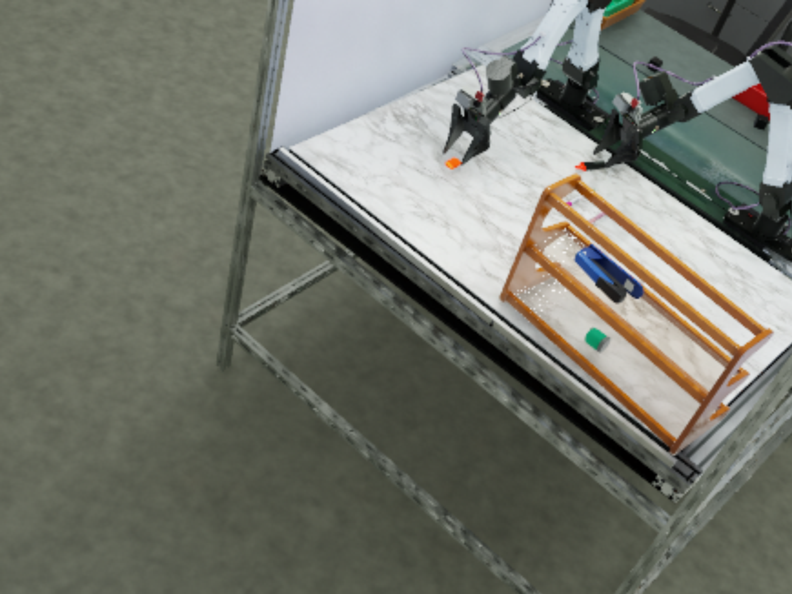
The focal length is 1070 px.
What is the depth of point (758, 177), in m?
2.793
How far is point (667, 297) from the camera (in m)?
1.933
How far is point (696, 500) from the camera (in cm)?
204.1
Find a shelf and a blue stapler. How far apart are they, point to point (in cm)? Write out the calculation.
Shelf: at (650, 336), depth ≈ 205.1 cm
Blue stapler: at (599, 265), depth ≈ 211.7 cm
Offset across the image ≈ 16.7 cm
Depth offset = 211.7 − 205.1 = 6.6 cm
Distance = √(offset across the image² + depth offset²) = √(16.7² + 6.6²) = 18.0 cm
